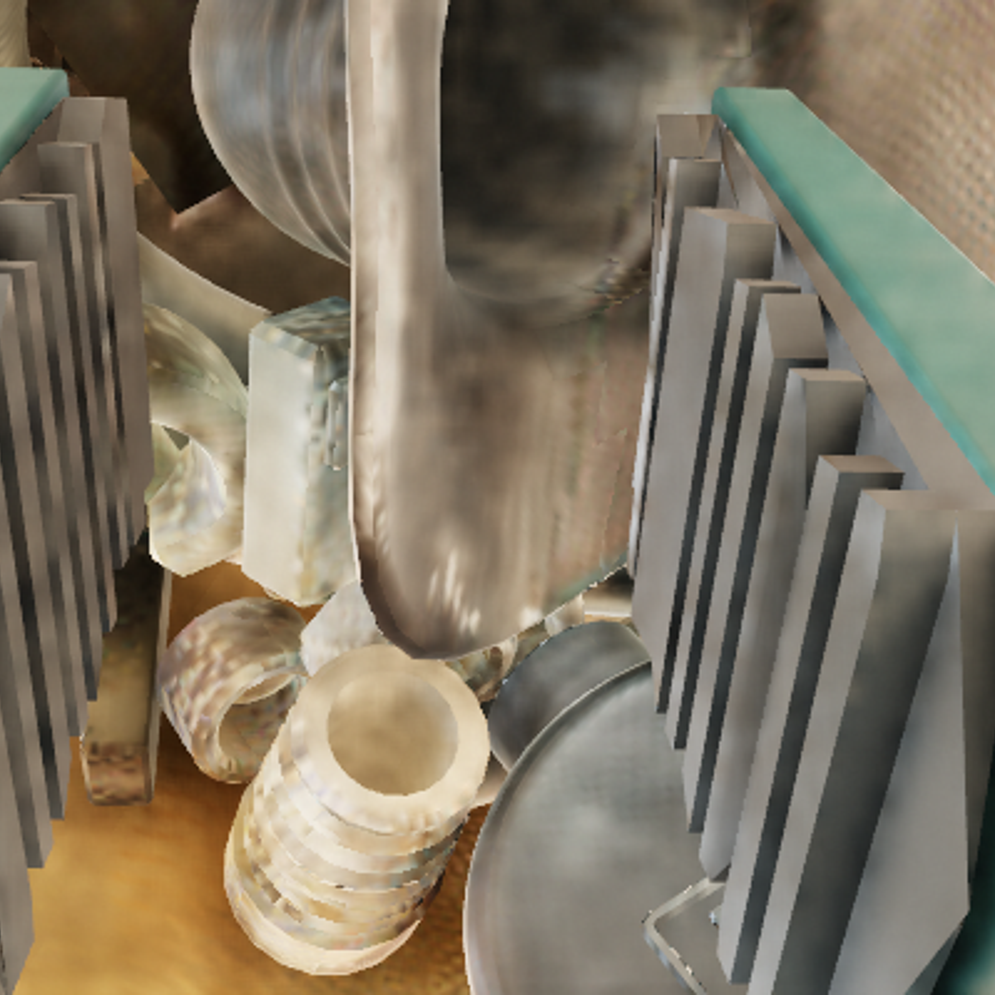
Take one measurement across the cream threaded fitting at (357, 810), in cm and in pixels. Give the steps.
Actual size ≈ 2.0 cm
Edge pixels: (258, 772), (455, 849)
Apparent size = √((455 - 258)² + (849 - 772)²) = 212 px
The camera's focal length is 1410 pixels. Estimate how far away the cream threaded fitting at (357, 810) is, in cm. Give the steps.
Depth = focal length × actual size / apparent size = 1410 × 2.0 / 212 = 13.3 cm
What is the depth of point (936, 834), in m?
0.04
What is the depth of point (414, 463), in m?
0.10
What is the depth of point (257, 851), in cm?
13.9
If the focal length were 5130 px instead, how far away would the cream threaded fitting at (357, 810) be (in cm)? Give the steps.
Depth = focal length × actual size / apparent size = 5130 × 2.0 / 212 = 48.4 cm
